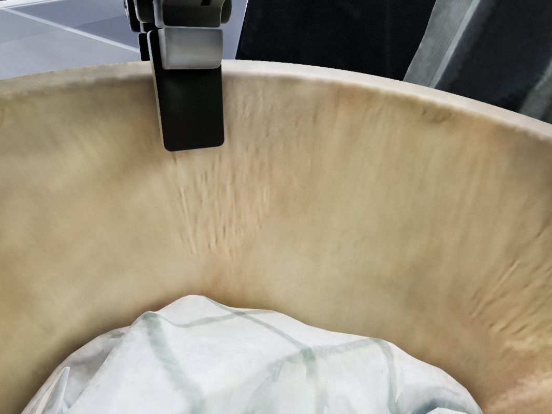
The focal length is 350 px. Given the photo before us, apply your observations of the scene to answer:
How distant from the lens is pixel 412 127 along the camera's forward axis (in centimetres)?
15.3

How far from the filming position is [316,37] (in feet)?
1.61

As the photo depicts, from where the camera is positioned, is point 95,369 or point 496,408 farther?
point 496,408

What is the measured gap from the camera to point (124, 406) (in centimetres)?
9.0

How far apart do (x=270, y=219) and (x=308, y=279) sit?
39mm

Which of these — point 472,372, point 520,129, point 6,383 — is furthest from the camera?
point 472,372

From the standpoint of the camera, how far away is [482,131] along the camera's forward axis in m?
0.14

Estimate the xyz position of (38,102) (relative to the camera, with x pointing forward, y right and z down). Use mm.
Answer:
(111, -77, -34)

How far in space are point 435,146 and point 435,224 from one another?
0.04 metres

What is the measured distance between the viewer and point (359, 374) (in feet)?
0.41

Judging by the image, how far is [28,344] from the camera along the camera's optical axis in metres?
0.12

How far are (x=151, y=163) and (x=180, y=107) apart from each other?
0.120ft

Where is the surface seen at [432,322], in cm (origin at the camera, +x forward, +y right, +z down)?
(17.1, 7.4, 5.5)

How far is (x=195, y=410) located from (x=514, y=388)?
13.7cm

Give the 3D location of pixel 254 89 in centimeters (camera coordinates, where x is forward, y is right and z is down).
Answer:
(14.6, -0.9, -4.9)

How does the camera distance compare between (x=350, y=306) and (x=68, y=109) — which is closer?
(x=68, y=109)

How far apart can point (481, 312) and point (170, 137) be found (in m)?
0.15

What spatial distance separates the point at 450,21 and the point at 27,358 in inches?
12.69

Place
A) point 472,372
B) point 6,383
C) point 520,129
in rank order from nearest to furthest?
1. point 6,383
2. point 520,129
3. point 472,372

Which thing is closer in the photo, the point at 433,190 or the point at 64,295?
the point at 64,295

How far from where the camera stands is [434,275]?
0.550 feet

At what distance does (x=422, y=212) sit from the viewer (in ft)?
0.54

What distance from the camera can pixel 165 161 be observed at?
144mm
